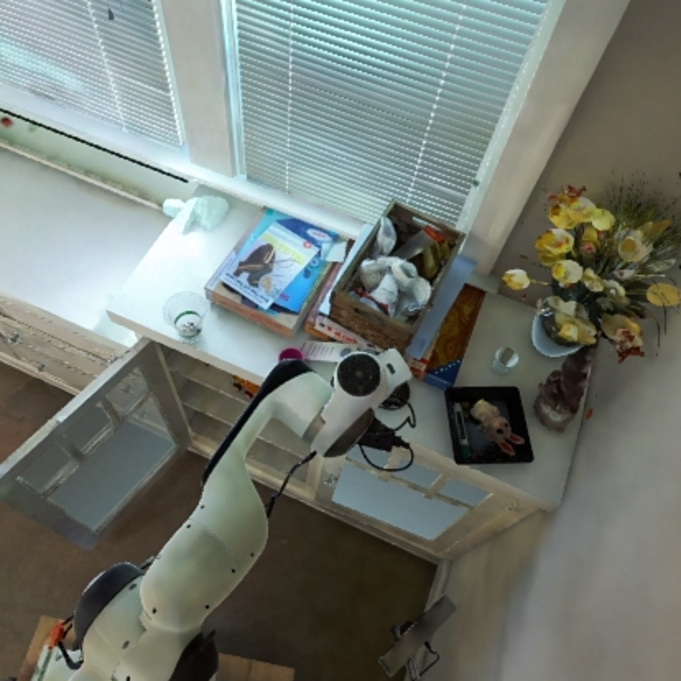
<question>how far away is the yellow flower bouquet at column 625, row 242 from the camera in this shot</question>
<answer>109 centimeters</answer>
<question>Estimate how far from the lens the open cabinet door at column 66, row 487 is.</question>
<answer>170 centimeters</answer>
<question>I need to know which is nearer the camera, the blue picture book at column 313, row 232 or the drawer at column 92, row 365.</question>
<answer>the blue picture book</answer>
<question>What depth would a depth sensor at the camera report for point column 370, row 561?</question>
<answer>228 centimeters</answer>
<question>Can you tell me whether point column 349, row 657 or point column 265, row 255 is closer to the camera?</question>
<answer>point column 265, row 255</answer>
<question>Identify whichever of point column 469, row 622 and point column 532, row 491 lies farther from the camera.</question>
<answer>point column 469, row 622</answer>
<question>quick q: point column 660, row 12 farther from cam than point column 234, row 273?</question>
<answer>no</answer>
